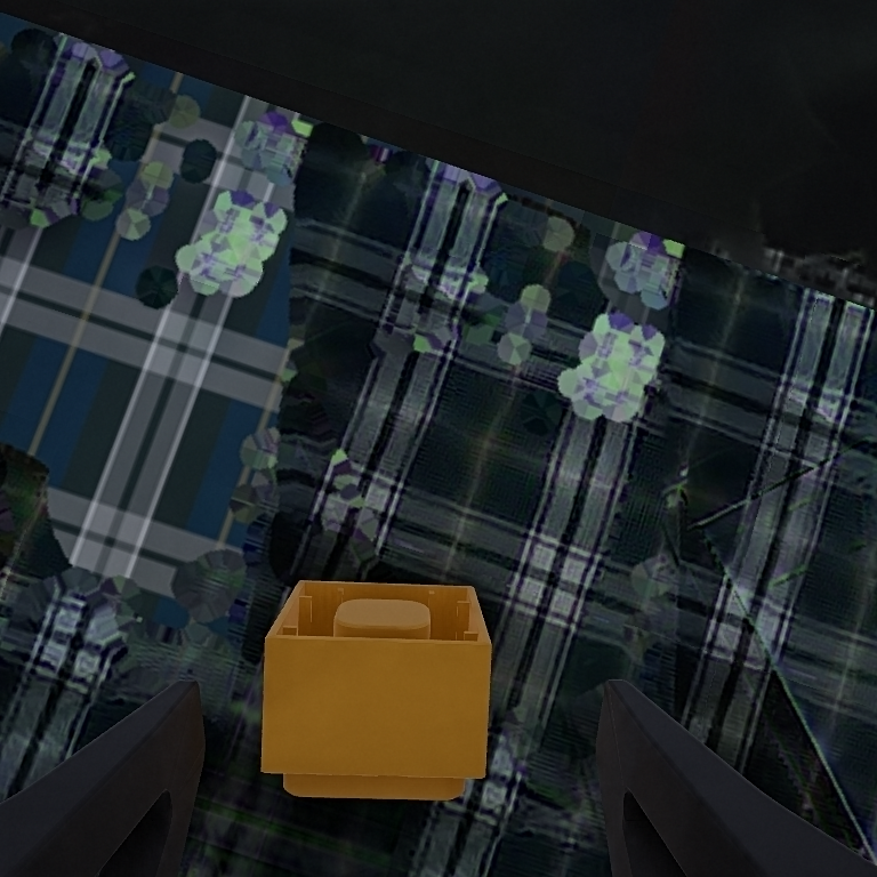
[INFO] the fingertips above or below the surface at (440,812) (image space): above
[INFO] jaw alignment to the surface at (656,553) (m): right by 0.047, up by 0.006
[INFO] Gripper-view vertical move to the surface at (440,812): down
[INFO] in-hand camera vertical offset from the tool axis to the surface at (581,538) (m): up by 0.008
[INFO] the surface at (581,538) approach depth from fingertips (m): 0.036
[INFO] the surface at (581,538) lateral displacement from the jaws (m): right by 0.033
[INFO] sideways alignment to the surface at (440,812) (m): right by 0.006
